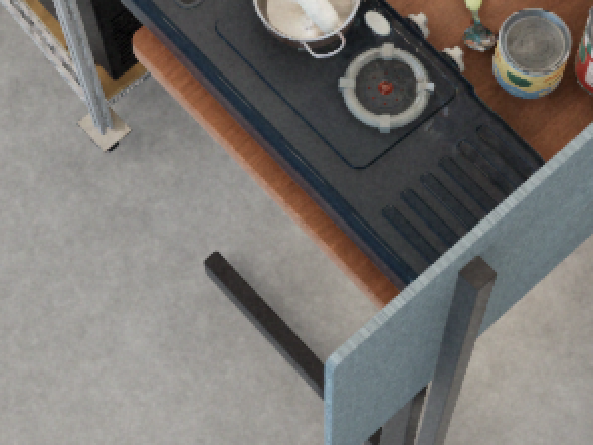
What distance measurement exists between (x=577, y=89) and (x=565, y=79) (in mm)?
15

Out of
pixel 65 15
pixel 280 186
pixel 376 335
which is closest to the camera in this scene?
pixel 376 335

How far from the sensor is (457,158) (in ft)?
4.727

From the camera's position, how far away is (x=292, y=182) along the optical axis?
58.39 inches

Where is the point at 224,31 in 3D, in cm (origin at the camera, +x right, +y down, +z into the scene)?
(-6.7, -17.7, 148.4)

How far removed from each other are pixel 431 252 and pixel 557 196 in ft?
0.490

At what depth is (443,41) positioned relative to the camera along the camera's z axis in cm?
153.0

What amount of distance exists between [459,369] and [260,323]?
0.678 m

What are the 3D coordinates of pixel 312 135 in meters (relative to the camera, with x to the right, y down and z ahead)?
(0.014, -0.078, 1.450)

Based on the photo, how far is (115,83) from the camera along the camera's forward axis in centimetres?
209.0

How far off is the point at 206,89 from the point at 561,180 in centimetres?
39.6

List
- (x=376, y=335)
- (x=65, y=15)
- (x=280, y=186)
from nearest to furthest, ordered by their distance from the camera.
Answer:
(x=376, y=335), (x=280, y=186), (x=65, y=15)

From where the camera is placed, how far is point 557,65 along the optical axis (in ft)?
4.783

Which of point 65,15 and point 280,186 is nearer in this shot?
point 280,186

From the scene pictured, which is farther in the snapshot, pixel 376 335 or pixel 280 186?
pixel 280 186

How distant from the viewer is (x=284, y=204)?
4.859 feet

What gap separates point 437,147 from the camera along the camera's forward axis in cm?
144.4

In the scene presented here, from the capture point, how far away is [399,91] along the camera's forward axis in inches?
57.34

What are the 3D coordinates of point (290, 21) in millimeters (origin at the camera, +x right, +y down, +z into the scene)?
(-5, -184, 1474)

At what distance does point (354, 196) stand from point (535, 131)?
19.2cm

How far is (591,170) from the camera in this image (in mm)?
1326

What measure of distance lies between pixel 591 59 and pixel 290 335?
758 mm
